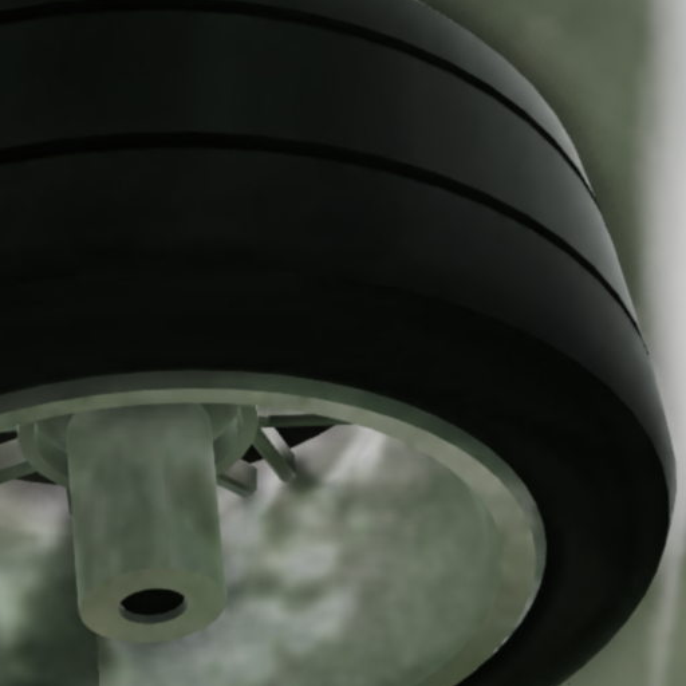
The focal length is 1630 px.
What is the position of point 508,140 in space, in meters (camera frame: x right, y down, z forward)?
(0.007, -0.008, 0.068)

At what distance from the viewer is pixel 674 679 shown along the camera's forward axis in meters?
0.12

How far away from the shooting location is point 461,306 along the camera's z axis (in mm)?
60

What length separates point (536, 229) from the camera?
2.59 inches

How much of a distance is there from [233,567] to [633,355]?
0.109 ft

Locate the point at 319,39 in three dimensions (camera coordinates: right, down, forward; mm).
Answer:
(-1, -12, 65)

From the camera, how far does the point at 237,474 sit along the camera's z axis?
9.6cm

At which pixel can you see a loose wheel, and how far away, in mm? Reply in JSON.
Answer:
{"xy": [62, 251], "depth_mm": 56}

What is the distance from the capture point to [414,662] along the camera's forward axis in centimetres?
8.3

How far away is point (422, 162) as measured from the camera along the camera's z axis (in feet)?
0.21

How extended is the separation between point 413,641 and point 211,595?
14 millimetres

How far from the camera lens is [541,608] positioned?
78mm

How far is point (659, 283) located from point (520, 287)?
0.04 meters

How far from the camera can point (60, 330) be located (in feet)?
0.19
